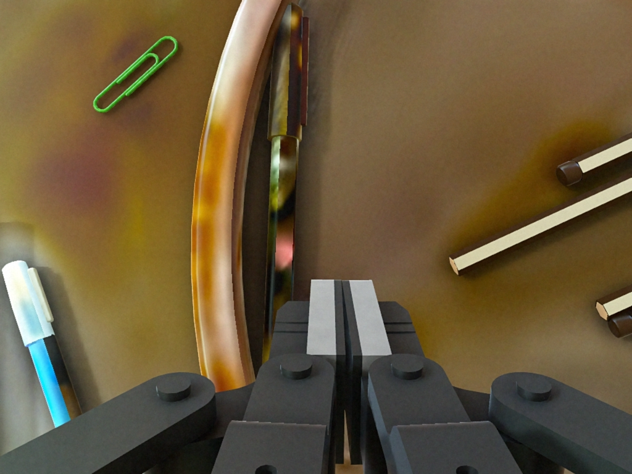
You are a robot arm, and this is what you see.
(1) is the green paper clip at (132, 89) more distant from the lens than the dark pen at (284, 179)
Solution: Yep
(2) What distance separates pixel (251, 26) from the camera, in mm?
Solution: 207 mm
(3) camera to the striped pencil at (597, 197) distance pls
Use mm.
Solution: 208 mm
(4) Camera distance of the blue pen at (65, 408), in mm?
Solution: 219 mm
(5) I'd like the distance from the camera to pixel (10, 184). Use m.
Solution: 0.242 m
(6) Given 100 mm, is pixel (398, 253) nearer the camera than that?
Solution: Nope
